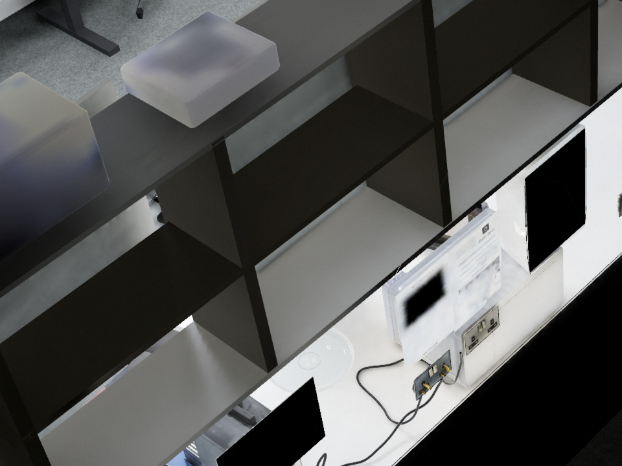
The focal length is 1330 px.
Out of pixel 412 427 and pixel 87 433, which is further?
pixel 412 427

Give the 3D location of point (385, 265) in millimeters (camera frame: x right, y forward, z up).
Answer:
(181, 3250, -78)

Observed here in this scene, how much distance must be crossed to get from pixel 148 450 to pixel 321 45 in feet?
3.16

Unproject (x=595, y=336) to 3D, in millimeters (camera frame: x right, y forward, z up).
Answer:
(902, 4240, -329)

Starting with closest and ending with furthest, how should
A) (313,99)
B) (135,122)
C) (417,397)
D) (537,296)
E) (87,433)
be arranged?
(135,122) → (87,433) → (313,99) → (417,397) → (537,296)

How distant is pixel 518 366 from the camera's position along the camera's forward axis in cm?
393.4

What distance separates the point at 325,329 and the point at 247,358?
199 mm

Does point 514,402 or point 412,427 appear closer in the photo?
point 412,427

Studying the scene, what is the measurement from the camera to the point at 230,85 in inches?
103.21

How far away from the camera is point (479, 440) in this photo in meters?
3.96

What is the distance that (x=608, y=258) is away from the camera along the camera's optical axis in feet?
13.46

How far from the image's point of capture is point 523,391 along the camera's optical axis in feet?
13.24

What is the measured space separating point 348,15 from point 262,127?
38.4 cm

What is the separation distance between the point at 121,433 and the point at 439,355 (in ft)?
3.72

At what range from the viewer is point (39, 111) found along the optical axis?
239.7cm

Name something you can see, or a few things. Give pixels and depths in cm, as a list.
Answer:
- wall socket (473, 336): 365.7 cm

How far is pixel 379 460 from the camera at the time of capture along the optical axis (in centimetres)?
366.5

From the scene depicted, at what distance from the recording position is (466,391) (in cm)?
379.9
